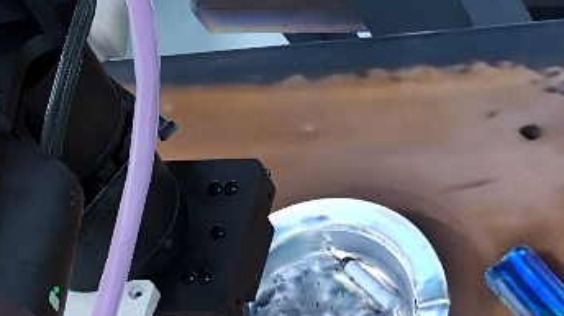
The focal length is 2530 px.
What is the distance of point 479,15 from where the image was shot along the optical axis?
1281mm

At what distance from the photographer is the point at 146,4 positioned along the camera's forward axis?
67.5 centimetres

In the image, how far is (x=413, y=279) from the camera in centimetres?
102.7

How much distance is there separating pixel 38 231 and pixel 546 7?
0.76m

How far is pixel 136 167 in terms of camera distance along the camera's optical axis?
2.165 ft

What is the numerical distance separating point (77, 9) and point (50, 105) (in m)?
0.03

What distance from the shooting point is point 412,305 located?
103.4cm

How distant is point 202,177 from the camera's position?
891mm

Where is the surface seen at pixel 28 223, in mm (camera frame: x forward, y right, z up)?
(770, -77, -20)

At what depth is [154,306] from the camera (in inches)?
33.89

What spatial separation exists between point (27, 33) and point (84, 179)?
0.07m

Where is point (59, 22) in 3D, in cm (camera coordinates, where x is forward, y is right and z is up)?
(77.4, -6.8, 4.2)

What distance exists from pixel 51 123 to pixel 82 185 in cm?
6.9

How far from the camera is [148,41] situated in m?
0.67
